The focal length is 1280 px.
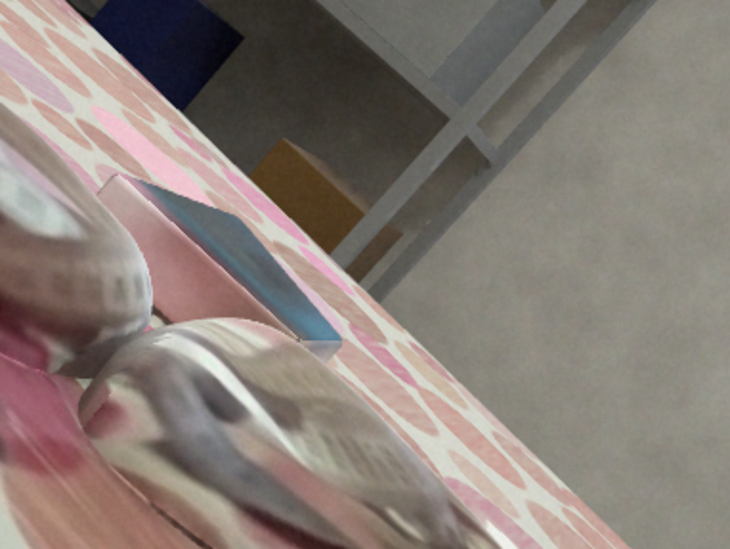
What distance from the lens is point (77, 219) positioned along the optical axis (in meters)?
0.297

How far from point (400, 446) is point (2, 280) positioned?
129 mm

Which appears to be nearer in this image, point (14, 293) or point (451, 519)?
point (14, 293)

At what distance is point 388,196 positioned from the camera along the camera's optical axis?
6.942ft

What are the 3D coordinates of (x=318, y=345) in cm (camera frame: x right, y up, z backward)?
(-1.6, -2.4, -42.5)

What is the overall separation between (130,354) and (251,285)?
0.406ft

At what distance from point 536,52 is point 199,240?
1.741 meters

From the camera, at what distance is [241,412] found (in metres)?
0.289

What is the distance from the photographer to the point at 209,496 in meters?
0.271

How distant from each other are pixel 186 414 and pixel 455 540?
0.086 meters

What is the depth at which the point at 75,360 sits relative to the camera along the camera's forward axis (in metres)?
0.294

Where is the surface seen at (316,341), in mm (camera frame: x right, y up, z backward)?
(-16, -22, -421)

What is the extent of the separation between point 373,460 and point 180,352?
0.208ft

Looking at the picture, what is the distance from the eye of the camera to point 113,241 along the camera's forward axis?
309 millimetres

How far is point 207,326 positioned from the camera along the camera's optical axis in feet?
1.117

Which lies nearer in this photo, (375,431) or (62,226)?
(62,226)

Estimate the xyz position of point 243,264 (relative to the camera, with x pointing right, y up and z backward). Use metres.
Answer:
(-0.041, 0.003, -0.433)

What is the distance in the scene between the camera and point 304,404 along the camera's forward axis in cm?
32.7

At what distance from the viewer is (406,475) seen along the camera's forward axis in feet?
1.099

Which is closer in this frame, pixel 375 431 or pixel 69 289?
pixel 69 289
